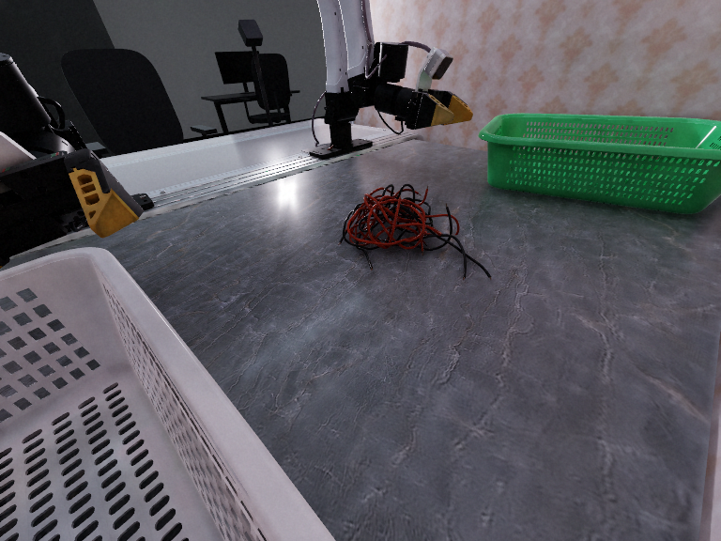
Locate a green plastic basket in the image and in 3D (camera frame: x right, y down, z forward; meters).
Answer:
(687, 182), at (0.462, -0.124, 0.387)

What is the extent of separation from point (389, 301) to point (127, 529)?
0.800ft

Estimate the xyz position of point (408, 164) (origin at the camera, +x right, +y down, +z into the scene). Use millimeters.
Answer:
(120, -263, 682)

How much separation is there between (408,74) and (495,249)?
0.81 metres

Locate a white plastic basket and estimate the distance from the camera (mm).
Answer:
(85, 294), 212 mm

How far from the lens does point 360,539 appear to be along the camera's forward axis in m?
0.15

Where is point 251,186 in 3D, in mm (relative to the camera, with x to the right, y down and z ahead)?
(-257, -198, 646)

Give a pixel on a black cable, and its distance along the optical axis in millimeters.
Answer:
(465,259), 337 millimeters

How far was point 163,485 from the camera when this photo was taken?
0.17 meters

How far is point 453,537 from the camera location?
15.0 cm

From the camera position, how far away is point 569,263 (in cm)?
33.8

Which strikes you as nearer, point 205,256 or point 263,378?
point 263,378

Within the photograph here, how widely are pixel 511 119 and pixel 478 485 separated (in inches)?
27.93

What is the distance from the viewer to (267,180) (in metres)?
0.67

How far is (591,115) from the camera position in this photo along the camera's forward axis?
1.857ft

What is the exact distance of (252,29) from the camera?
43.70 inches

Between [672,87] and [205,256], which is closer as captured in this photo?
[205,256]

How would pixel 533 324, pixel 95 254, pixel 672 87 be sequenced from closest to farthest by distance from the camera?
pixel 95 254, pixel 533 324, pixel 672 87

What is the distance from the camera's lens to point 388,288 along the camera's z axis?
31.6 cm

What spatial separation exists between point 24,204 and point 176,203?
316 millimetres
